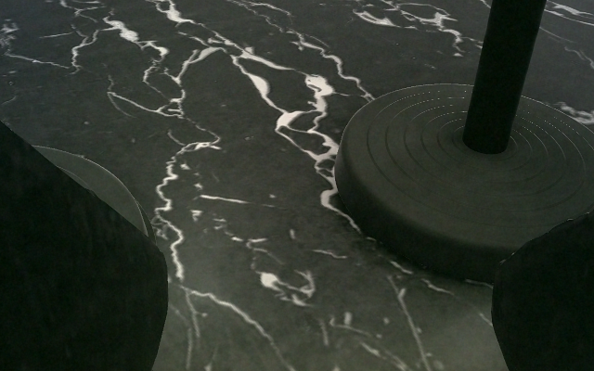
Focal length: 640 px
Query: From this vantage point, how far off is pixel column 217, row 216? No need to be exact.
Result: The depth is 0.23 m.
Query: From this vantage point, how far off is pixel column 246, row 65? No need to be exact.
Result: The depth is 0.32 m.
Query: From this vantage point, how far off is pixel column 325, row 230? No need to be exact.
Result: The depth is 0.23 m.
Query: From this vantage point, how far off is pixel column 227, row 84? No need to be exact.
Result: The depth is 0.31 m.
